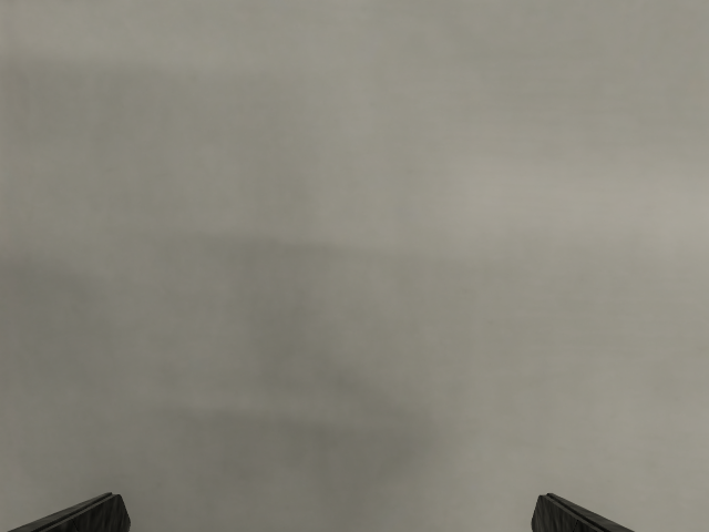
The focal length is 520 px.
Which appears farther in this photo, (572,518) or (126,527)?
(126,527)

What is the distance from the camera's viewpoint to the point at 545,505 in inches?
4.34

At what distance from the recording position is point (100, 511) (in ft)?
0.35

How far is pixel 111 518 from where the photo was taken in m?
0.11

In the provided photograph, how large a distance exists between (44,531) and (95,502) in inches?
0.73

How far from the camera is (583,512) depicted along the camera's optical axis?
3.83 inches

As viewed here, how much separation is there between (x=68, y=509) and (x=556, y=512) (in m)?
0.10

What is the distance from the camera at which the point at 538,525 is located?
0.375 ft

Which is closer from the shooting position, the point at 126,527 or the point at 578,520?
the point at 578,520

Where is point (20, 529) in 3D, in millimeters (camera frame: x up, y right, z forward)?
(-44, -56, 88)

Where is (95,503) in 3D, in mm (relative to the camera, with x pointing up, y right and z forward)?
(-48, -53, 106)

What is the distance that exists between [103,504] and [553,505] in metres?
0.09

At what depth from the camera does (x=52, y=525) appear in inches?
3.59

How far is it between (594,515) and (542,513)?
0.063 ft

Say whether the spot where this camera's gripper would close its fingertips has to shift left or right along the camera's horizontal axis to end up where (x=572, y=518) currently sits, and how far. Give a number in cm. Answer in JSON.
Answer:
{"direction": "right", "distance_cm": 4.7}

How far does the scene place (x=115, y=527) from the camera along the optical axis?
4.45 inches

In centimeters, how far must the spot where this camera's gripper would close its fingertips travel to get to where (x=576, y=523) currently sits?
5.0

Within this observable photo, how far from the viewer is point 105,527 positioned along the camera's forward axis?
10.8 cm

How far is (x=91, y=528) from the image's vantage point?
0.336ft

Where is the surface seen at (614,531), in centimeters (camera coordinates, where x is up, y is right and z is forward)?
(-4.4, 4.3, 8.6)

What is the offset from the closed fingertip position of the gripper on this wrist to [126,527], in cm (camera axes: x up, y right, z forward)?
(-1.2, -4.5, 0.6)

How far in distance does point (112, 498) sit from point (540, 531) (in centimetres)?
9.2
